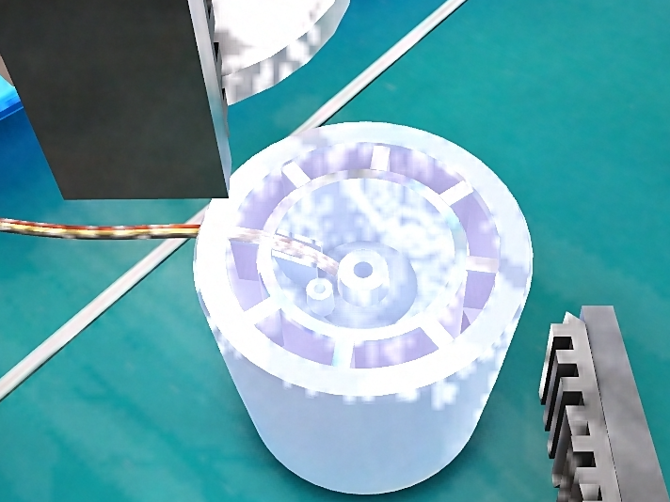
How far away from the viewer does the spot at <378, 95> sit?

The camera is 285 millimeters from the spot at <378, 95>.

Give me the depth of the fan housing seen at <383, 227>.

About 207 millimeters from the camera.

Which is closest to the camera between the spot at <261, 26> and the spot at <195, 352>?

Closer: the spot at <261, 26>

